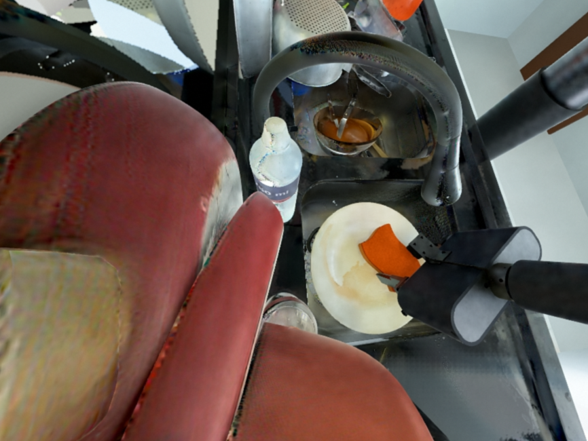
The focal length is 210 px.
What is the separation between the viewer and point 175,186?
0.212 feet

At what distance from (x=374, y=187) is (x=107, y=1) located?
1.582 ft

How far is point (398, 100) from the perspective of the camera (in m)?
0.598

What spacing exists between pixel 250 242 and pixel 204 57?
0.257 metres

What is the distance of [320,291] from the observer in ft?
1.293

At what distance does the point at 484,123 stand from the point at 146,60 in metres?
0.925

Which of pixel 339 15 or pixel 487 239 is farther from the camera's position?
pixel 339 15

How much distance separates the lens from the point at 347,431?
6.4 cm

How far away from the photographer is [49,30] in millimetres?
77

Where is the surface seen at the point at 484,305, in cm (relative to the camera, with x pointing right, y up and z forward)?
(19.5, -8.6, 19.1)

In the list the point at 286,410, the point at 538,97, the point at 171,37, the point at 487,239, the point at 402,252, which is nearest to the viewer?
the point at 286,410

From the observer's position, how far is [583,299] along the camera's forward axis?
0.128 metres

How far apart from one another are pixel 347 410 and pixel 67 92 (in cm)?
14.8

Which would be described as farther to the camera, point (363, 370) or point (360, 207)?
point (360, 207)

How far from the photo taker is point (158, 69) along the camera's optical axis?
143 millimetres

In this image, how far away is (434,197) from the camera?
246mm

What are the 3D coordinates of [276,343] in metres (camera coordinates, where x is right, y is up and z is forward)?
(-0.006, -0.053, 0.093)

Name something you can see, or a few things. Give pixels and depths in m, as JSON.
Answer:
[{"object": "bowl", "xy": [362, 122], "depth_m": 0.600}, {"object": "red round cookware", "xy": [186, 409], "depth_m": 0.052}]
